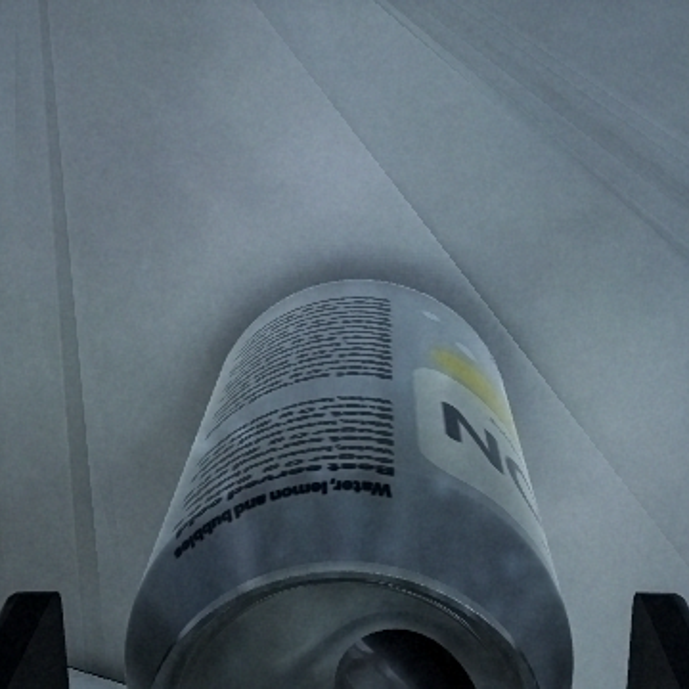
Operator: tcp to the surface at (596, 318) along the approach axis, how far
In centimetres, please.
Robot: 8.7
Operator: Does the end effector need a leftward or rightward shift to align with the surface at (596, 318)?
Robot: right
